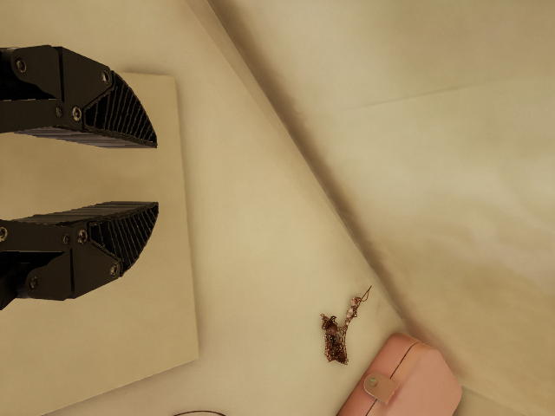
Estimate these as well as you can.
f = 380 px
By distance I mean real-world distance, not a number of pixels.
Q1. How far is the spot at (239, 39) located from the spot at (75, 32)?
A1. 12.0 centimeters

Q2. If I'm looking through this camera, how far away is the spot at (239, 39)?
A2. 30.8 centimeters

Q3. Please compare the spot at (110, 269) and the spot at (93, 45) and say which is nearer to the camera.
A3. the spot at (110, 269)

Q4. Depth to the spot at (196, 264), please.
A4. 31.3 centimeters

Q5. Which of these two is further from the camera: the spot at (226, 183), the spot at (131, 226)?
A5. the spot at (226, 183)

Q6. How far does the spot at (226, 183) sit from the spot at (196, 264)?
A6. 7.3 centimeters

